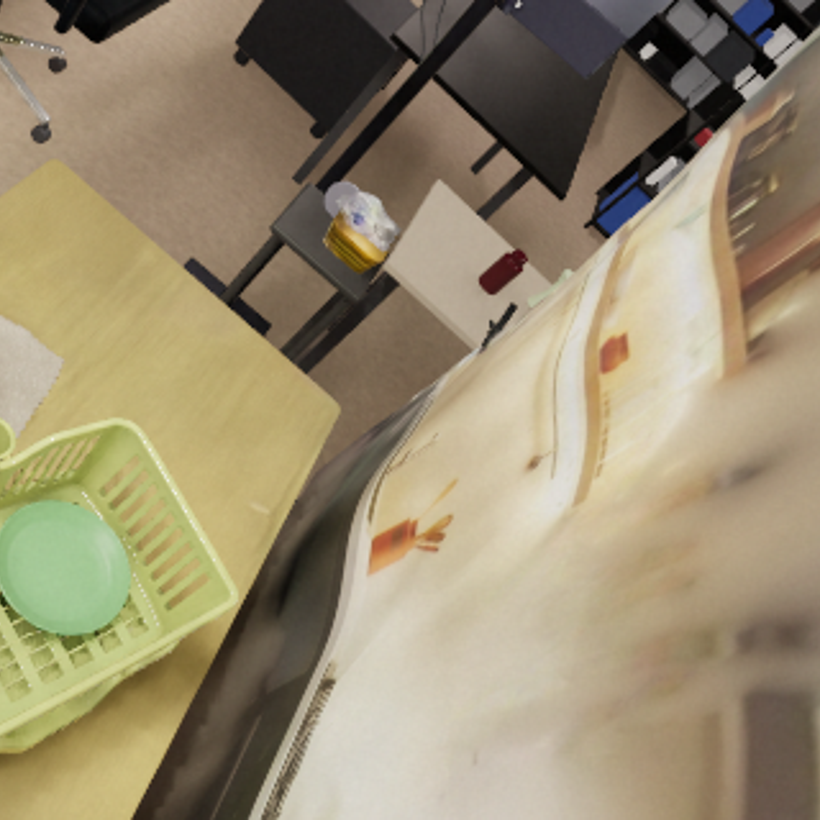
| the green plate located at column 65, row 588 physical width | 17.8 centimetres |
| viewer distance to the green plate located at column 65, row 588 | 119.3 centimetres |
